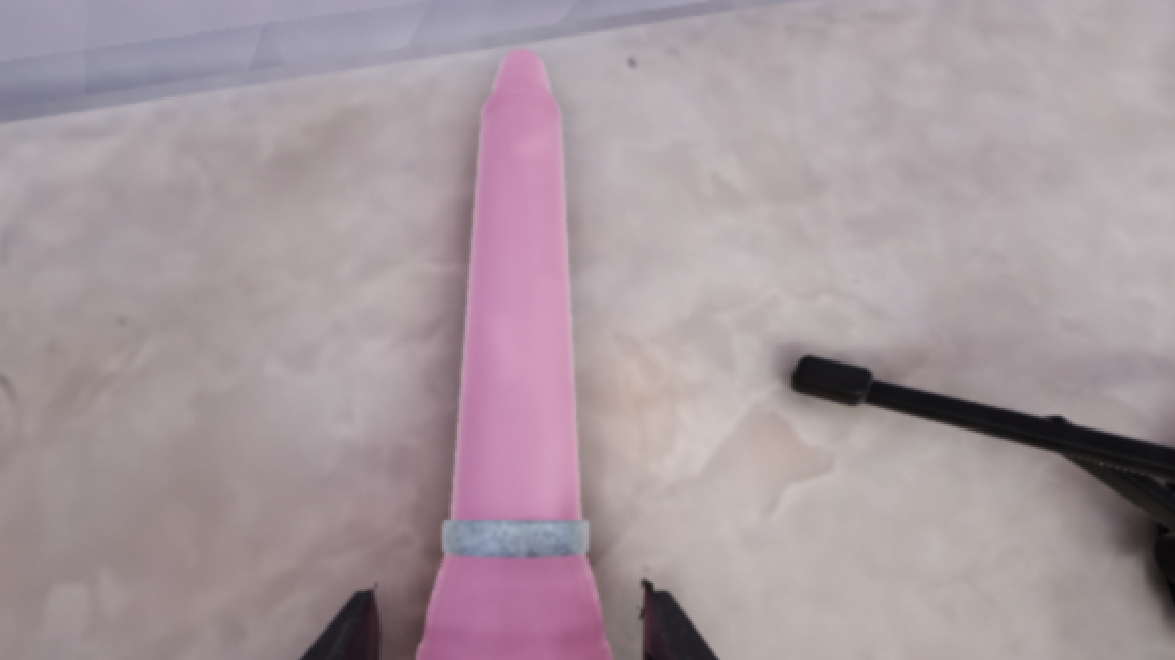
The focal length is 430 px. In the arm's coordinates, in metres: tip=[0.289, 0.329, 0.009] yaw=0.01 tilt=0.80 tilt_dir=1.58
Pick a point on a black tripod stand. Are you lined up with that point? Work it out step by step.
Black tripod stand: at (1115, 455)
Going straight down, the gripper lands at: (513, 587)
Offset right in the picture ≈ 0.137 m
Offset up in the picture ≈ 0.034 m
Picture right, in the arm's axes = (cos(yaw), sin(yaw)) = (cos(0.01), sin(0.01)) = (1.000, 0.010)
Picture up, in the arm's axes = (-sin(yaw), cos(yaw)) = (-0.010, 1.000)
Move = offset right × picture right + offset up × picture up = 0.137 × (1.000, 0.010) + 0.034 × (-0.010, 1.000) = (0.137, 0.035) m
Goal = tip + move = (0.289, 0.329) + (0.137, 0.035) = (0.426, 0.364) m
Distance to move = √(0.137² + 0.035²) = 0.141 m
Lined up (within 0.02 m)? 0.141 ≥ 0.02, so no
